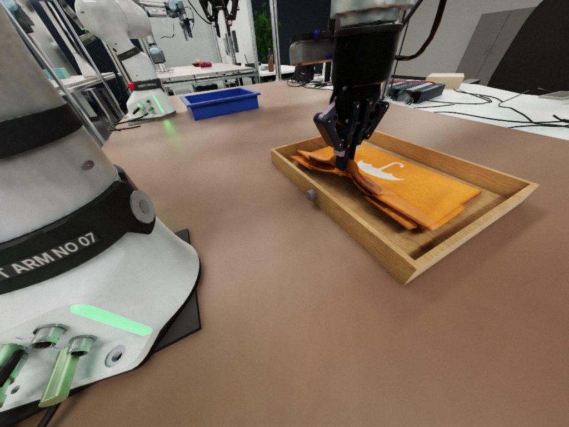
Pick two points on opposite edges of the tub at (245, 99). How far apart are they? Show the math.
Actual size ≈ 34.0 cm
Edges: (187, 108), (257, 98)
Apparent size = sqrt((257 - 187)^2 + (108 - 98)^2) = 71 px
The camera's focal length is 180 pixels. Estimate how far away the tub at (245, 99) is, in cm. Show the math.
Depth = focal length * actual size / apparent size = 180 * 34.0 / 71 = 86.2 cm
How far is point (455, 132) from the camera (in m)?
0.561
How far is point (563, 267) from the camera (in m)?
0.228
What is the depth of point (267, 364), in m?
0.176
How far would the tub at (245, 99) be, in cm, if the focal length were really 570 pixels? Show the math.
Depth = focal length * actual size / apparent size = 570 * 34.0 / 71 = 273.0 cm
